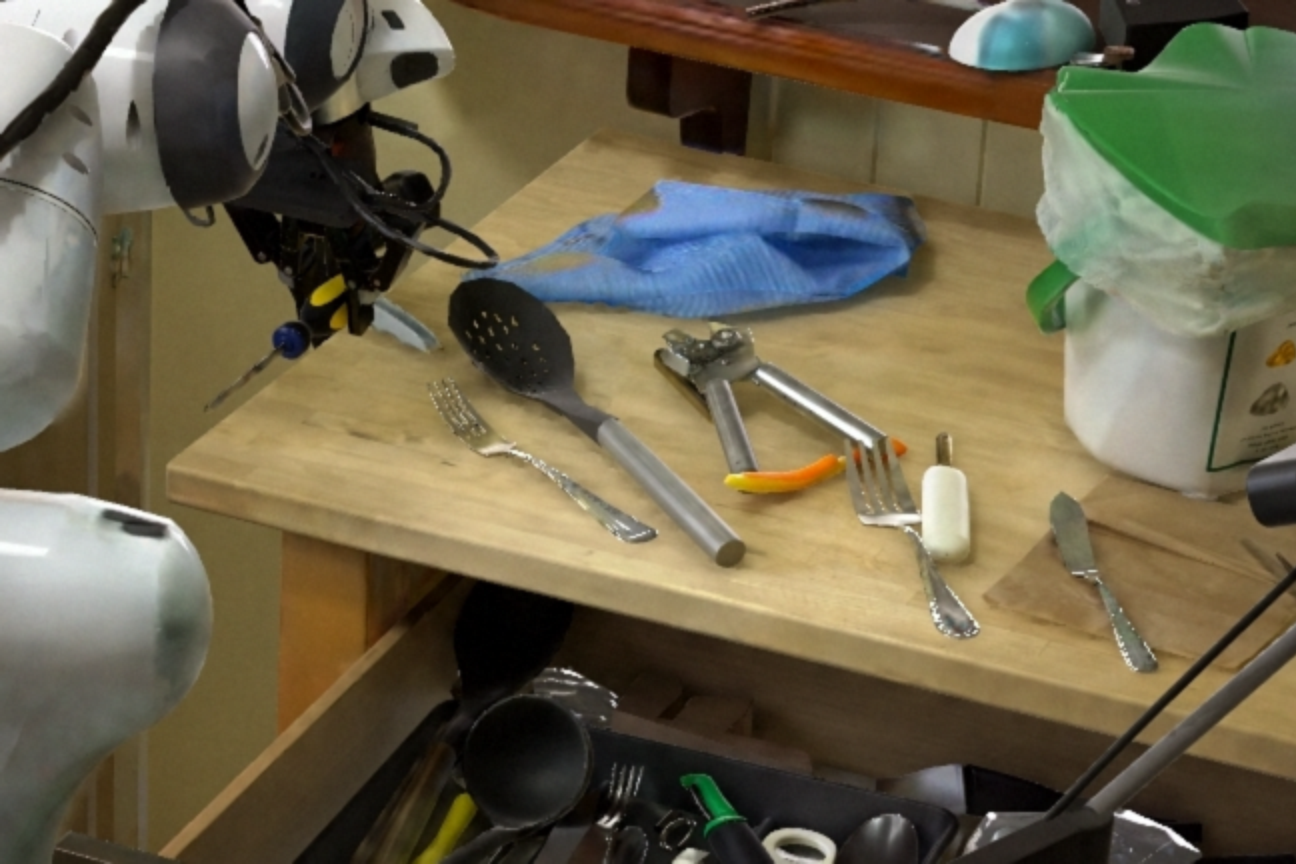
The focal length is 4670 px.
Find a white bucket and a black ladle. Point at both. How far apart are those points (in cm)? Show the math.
White bucket: at (1249, 311), depth ≈ 283.6 cm
Black ladle: at (519, 793), depth ≈ 286.1 cm
Gap in the image plane ≈ 53.4 cm
Depth gap = 286.1 − 283.6 = 2.5 cm
Straight-line distance = √(gap in the image plane² + depth gap²) = √(53.4² + 2.5²) = 53.5 cm
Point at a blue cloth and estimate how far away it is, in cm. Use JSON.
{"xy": [669, 247], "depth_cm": 316.6}
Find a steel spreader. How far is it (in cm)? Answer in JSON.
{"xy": [1075, 519], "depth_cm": 283.9}
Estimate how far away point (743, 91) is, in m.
3.401
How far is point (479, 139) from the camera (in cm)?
351.9
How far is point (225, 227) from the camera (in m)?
3.634
